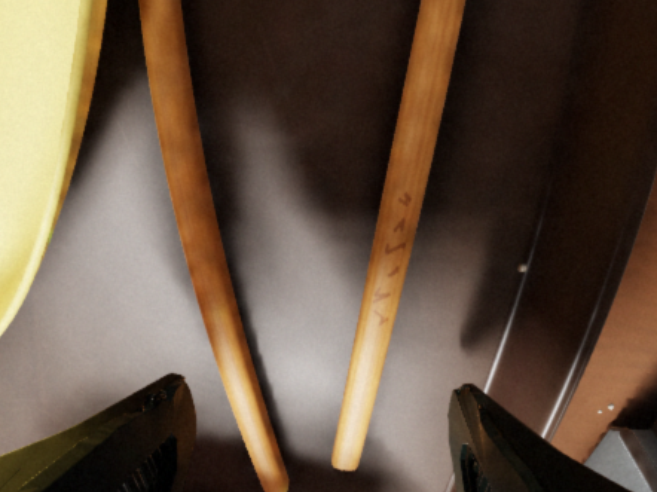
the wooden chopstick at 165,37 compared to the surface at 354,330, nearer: wooden chopstick at 165,37
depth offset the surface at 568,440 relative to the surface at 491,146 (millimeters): 39
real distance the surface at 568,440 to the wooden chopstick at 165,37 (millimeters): 147
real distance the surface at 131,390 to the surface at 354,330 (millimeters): 63
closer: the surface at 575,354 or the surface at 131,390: surface at 575,354
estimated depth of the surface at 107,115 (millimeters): 87
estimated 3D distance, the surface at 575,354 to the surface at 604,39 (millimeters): 63
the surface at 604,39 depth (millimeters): 71
